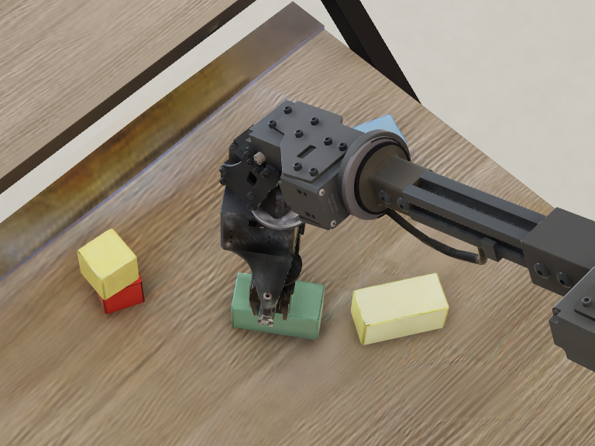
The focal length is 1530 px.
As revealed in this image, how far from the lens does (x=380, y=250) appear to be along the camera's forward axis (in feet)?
3.585

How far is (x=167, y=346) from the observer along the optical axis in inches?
41.20

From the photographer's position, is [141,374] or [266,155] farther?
[141,374]

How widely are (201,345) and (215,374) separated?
2.4 cm

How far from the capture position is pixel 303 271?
108.1 centimetres

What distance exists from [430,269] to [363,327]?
83mm

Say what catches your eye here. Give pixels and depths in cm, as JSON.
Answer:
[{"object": "long yellow block", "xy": [406, 303], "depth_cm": 103.7}, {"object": "yellow cube", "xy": [115, 262], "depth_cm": 101.2}]

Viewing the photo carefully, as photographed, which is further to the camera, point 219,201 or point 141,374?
point 219,201

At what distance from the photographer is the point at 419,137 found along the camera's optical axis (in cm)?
114.6

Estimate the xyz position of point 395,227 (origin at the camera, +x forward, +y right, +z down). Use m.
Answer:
(1.103, 0.071, 0.003)

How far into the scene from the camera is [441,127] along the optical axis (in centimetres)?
115.2

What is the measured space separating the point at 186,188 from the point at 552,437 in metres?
0.318

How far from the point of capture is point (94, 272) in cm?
100.8

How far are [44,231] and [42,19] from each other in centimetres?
15.4

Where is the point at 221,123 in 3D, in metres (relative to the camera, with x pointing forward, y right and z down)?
(1.147, -0.057, -0.075)

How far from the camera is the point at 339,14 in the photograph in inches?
46.04

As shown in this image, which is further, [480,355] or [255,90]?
[255,90]

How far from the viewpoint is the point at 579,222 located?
28.49 inches
